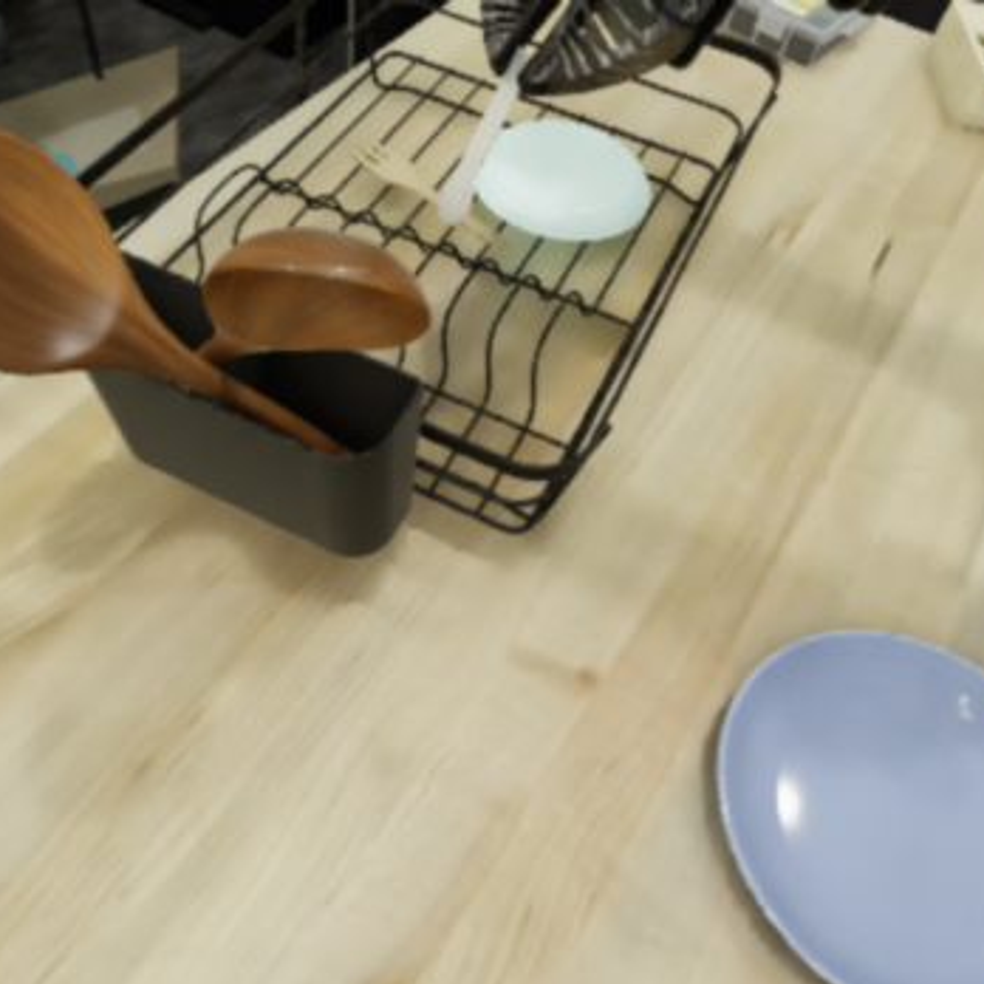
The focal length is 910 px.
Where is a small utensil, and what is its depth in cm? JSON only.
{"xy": [462, 182], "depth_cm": 35.8}
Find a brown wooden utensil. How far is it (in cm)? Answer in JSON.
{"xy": [284, 281], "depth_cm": 29.4}
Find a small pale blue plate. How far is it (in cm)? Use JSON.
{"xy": [583, 171], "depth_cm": 60.4}
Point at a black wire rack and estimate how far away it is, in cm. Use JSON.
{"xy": [572, 465], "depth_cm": 38.8}
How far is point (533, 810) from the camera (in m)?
0.400
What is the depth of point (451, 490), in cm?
49.3
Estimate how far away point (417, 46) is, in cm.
73.9
